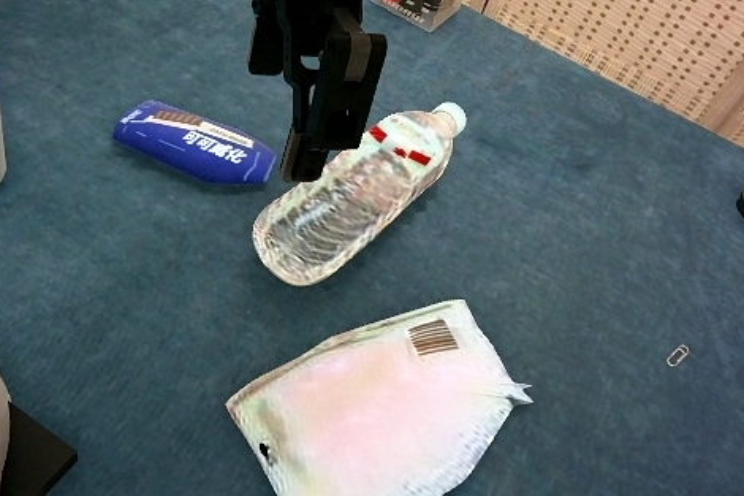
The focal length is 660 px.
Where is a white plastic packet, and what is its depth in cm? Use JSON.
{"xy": [355, 436], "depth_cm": 37.4}
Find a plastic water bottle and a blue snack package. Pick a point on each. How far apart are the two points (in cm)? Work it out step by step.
Plastic water bottle: pixel (372, 181), depth ≈ 46.4 cm
Blue snack package: pixel (186, 149), depth ≈ 49.7 cm
Difference across the image ≈ 14.1 cm
Depth difference = 49.7 − 46.4 = 3.3 cm
Straight-line distance = √(difference across the image² + depth difference²) = √(14.1² + 3.3²) = 14.5 cm
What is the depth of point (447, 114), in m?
0.57
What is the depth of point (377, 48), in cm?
28.0
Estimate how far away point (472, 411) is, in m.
0.41
